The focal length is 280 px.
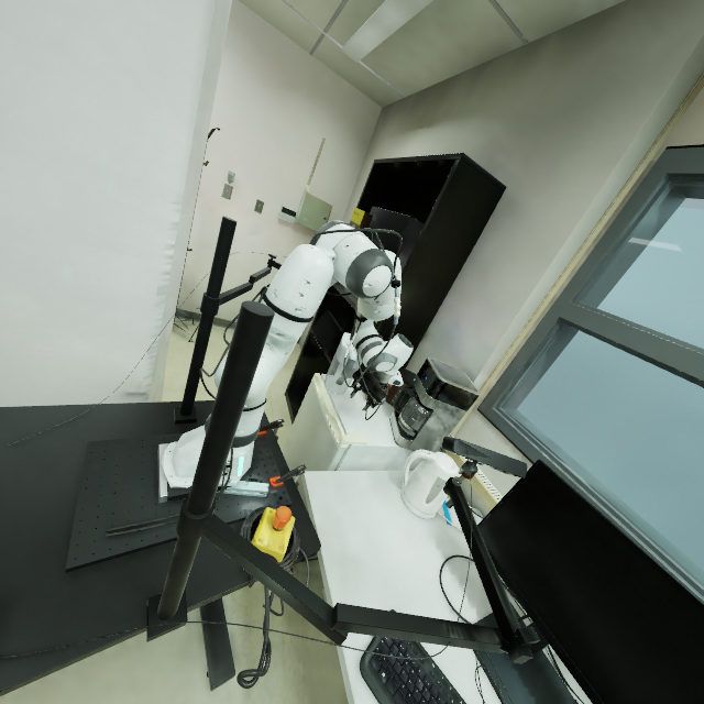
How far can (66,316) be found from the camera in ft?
2.929

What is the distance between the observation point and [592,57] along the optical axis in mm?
1076

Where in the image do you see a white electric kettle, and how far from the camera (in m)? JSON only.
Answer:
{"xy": [422, 498], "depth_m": 1.070}

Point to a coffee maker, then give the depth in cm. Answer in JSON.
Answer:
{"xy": [452, 392], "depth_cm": 109.2}

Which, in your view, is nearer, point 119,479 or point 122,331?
point 119,479

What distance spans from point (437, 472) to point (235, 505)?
27.24 inches

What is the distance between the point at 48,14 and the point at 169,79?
223mm

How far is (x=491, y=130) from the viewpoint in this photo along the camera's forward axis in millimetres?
1452

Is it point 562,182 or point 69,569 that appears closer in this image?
point 69,569

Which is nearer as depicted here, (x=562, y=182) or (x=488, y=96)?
(x=562, y=182)

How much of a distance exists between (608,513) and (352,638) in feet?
2.787

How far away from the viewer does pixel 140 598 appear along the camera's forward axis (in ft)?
1.741

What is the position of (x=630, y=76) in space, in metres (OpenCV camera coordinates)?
(0.942, -0.931, 0.956)

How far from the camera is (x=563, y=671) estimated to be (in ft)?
2.702

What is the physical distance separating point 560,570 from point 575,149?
1.398m

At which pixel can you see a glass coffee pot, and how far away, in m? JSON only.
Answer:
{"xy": [415, 407], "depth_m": 1.200}

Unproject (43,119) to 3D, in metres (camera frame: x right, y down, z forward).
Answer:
(-0.739, -0.557, 0.677)

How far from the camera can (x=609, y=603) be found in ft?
2.020

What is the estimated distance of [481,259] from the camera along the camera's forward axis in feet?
4.483

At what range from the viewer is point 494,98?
4.824ft
